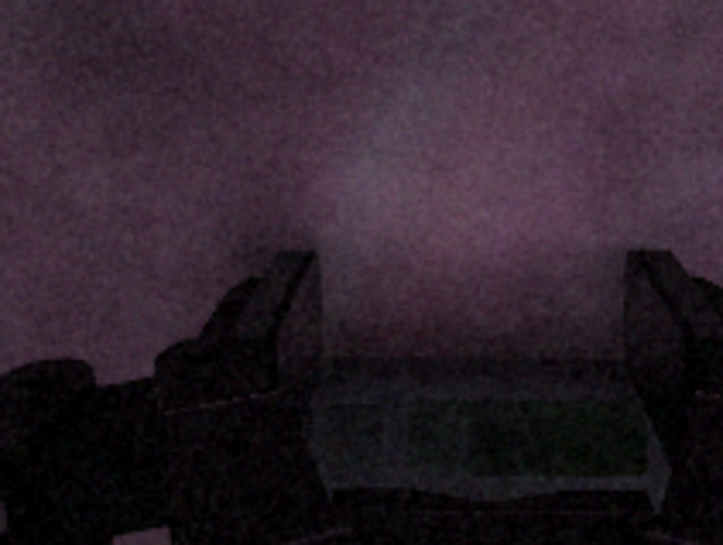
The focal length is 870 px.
<question>Give me the range from the camera to the spot at [152, 443]. No need to be exact.</question>
<answer>11 centimetres</answer>
<question>Give me the range from the camera to the spot at [378, 509]. No need to be exact.</question>
<answer>9 centimetres</answer>
<question>Give me the range from the camera to the spot at [299, 529]. No need to be exact.</question>
<answer>7 centimetres</answer>
<question>Give me the range from the camera to the spot at [80, 522]. No need to be exact.</question>
<answer>11 centimetres</answer>
<question>Give me the range from the camera to the spot at [501, 399]. No need to be exact.</question>
<answer>15 centimetres</answer>
